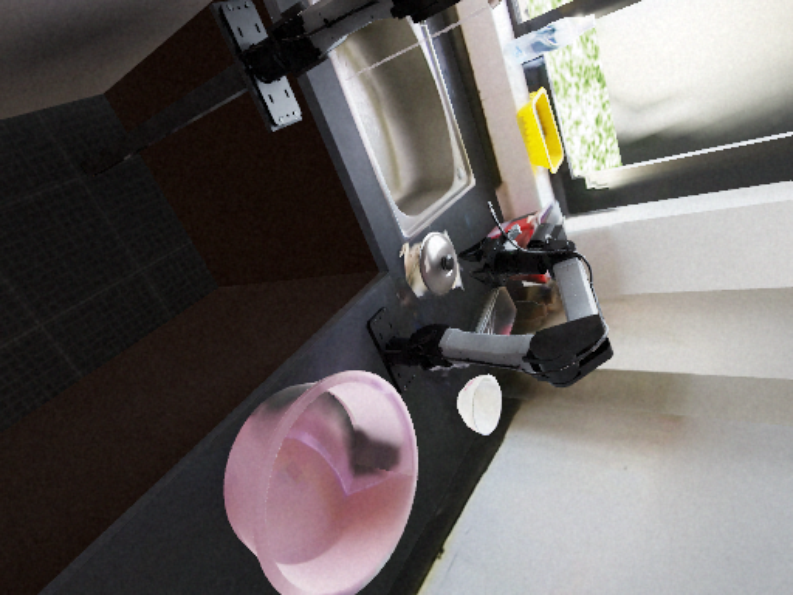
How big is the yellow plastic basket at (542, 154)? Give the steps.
Physical size: about 20.0 cm
Edge pixels: (529, 101), (550, 171)
Size in pixels = sqrt((550 - 529)^2 + (171 - 101)^2) = 73 px
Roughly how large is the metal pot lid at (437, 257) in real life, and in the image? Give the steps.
Physical size: about 16.1 cm
Edge pixels: (437, 232), (437, 295)
Size in pixels = 295 - 232 = 63 px
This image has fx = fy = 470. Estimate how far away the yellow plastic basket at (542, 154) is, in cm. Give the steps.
Distance = focal length * physical size / size in pixels = 470 * 20.0 / 73 = 128.8 cm
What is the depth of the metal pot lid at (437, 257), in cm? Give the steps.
Distance = focal length * physical size / size in pixels = 470 * 16.1 / 63 = 120.1 cm
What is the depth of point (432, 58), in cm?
125.7
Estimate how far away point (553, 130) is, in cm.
138.0
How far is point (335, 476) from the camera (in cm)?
92.1
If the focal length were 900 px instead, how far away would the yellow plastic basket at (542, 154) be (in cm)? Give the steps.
Distance = focal length * physical size / size in pixels = 900 * 20.0 / 73 = 246.6 cm
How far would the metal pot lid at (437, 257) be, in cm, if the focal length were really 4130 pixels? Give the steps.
Distance = focal length * physical size / size in pixels = 4130 * 16.1 / 63 = 1055.4 cm
